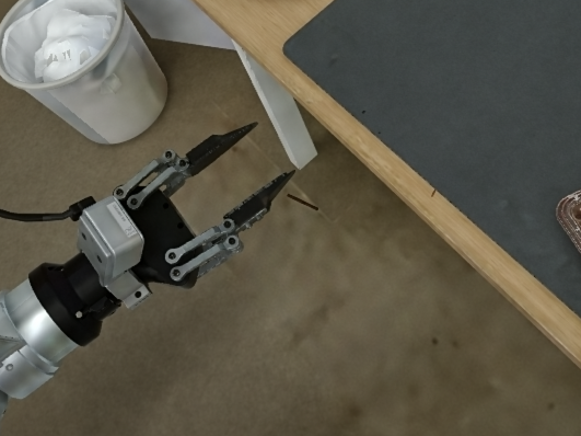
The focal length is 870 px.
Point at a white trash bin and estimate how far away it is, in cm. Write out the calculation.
Position in the image: (99, 59)
Opposite edges: (16, 2), (163, 106)
Apparent span = sqrt((163 - 16)^2 + (106 - 2)^2) = 180 px
Actual span ≈ 34.4 cm
Depth = focal length * actual span / apparent span = 870 * 34.4 / 180 = 166.3 cm
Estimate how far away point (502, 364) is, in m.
1.388
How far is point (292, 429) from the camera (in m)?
1.405
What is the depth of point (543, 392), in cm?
135.2
